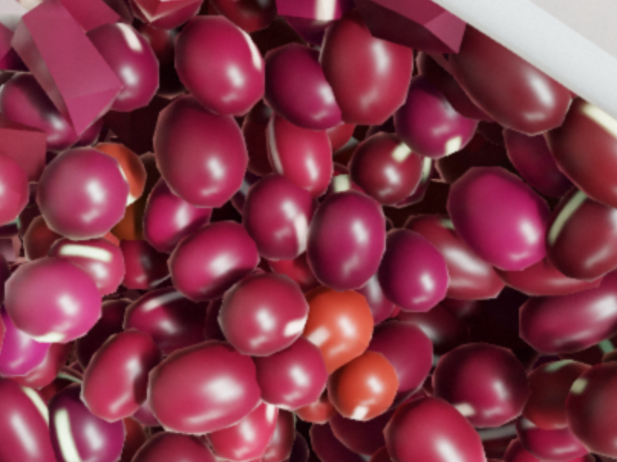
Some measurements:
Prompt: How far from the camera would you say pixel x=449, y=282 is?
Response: Seen from the camera, pixel x=449, y=282 lies at a depth of 0.090 metres.

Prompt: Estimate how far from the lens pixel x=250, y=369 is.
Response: In this image, the depth of pixel x=250, y=369 is roughly 0.083 metres.

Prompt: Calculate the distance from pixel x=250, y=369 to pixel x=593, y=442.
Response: The segment joining pixel x=250, y=369 and pixel x=593, y=442 has a length of 0.024 metres.

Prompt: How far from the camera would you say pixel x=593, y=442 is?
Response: The camera is separated from pixel x=593, y=442 by 0.081 metres.

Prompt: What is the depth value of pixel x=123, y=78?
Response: The depth of pixel x=123, y=78 is 0.081 metres.

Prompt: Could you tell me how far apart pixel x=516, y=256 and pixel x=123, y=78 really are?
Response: Between pixel x=516, y=256 and pixel x=123, y=78, the distance is 0.032 metres.

